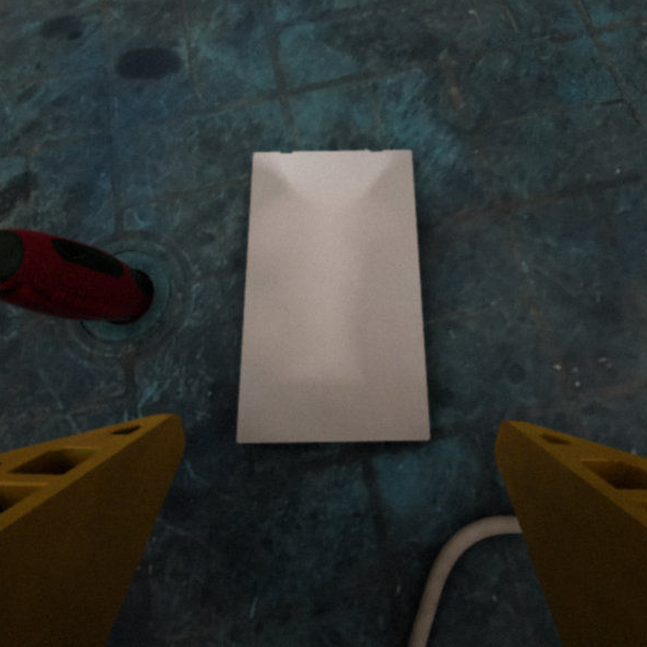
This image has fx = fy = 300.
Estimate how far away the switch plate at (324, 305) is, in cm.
12.5
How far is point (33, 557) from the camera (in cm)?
5.0
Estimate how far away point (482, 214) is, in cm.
14.5
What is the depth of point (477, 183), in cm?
14.8
